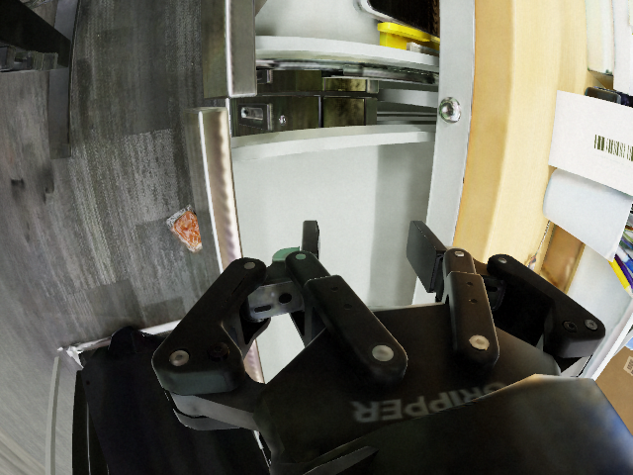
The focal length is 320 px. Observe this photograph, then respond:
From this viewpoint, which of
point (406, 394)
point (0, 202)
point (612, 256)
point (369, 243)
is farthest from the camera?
point (0, 202)

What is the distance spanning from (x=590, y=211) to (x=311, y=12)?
0.309 metres

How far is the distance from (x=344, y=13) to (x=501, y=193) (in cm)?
21.3

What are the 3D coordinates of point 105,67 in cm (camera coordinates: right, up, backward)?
(-63.9, 51.3, -71.0)

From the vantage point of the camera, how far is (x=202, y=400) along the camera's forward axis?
2.68 inches

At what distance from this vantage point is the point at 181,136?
92.8 cm

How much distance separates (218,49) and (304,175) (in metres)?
0.153

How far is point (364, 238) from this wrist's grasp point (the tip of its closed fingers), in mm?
209

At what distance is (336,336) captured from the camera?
7.7 centimetres

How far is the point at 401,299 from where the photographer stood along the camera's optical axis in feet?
1.521

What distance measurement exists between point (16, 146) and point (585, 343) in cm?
120.7

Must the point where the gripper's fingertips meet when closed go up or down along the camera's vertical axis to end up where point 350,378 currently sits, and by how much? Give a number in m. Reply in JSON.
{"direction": "down", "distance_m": 0.034}

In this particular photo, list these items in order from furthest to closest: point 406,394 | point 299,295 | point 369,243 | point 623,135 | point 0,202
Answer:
point 0,202
point 369,243
point 623,135
point 299,295
point 406,394

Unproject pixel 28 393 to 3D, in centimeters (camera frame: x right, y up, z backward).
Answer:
(-131.7, -71.2, -88.6)

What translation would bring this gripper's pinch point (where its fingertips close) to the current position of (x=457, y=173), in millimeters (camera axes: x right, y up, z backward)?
(92, 52, -75)

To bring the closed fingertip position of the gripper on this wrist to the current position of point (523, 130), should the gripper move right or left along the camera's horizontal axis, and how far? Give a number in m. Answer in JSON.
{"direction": "right", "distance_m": 0.134}

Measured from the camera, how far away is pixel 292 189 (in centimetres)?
29.8

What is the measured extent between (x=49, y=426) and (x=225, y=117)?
119.8 centimetres

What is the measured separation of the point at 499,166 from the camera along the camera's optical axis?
0.203 m

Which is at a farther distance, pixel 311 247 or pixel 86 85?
pixel 86 85

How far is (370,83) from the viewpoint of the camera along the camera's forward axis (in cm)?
30.8

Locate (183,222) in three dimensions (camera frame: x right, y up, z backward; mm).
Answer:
(-461, 53, -1030)

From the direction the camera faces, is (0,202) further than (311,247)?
Yes

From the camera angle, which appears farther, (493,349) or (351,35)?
(351,35)

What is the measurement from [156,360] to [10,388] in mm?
1680

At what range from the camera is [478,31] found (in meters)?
0.180

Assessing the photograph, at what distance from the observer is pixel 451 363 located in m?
0.070
